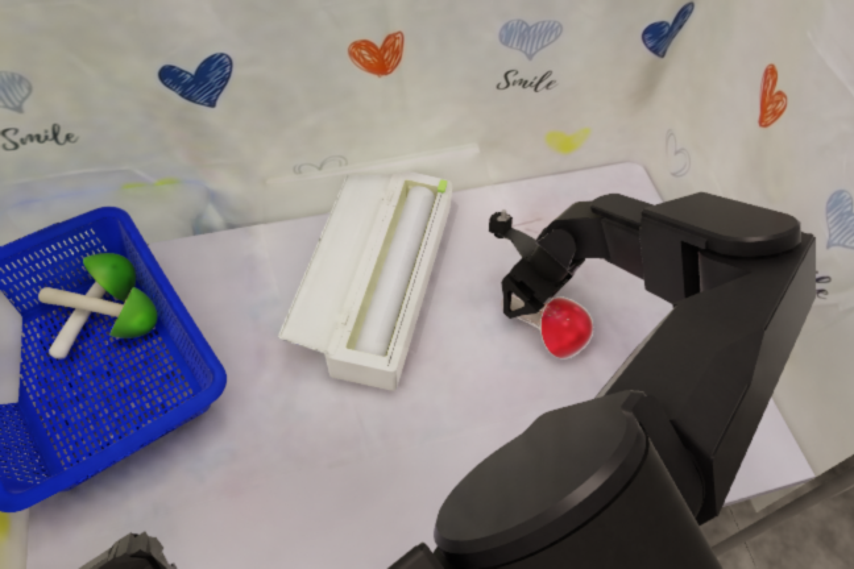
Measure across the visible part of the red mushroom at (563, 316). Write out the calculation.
Physical size ≈ 7.4 cm
Edge pixels: (542, 339), (577, 302)
Size in the image = sqrt((577 - 542)^2 + (339 - 302)^2) = 51 px
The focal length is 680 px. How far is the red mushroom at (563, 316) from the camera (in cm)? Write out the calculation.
Distance = focal length * physical size / size in the image = 680 * 7.4 / 51 = 98.7 cm
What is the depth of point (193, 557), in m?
0.81
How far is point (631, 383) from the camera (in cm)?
43.0
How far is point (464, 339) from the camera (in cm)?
101.2
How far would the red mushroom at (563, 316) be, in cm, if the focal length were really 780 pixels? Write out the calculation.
Distance = focal length * physical size / size in the image = 780 * 7.4 / 51 = 113.2 cm
